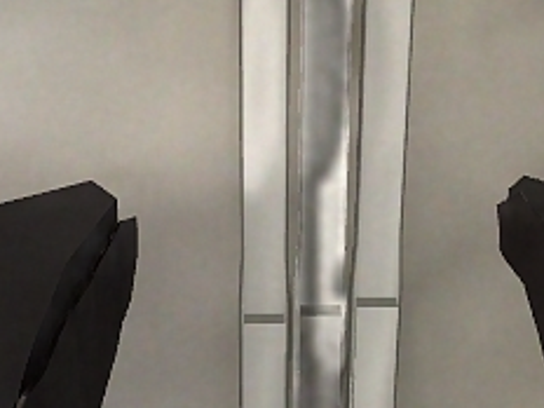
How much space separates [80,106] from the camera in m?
0.139

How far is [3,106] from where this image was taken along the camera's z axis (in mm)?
139

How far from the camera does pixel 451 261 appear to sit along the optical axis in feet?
0.487

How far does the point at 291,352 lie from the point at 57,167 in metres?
0.034

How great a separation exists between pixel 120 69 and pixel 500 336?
0.171ft

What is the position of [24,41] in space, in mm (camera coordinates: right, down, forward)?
(-25, -16, 136)

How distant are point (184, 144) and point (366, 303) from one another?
2.6cm

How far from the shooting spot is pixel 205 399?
0.157 m

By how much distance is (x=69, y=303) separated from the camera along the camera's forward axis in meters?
0.100

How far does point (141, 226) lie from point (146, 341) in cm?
1.5

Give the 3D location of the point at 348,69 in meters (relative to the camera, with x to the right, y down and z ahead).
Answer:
(0.008, -0.013, 0.136)

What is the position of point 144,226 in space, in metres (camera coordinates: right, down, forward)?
(-0.014, 0.002, 0.146)

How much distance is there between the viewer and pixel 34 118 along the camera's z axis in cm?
14.0

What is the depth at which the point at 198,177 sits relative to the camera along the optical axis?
0.470 feet

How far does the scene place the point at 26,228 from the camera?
0.107m

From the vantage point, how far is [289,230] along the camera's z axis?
0.480 feet
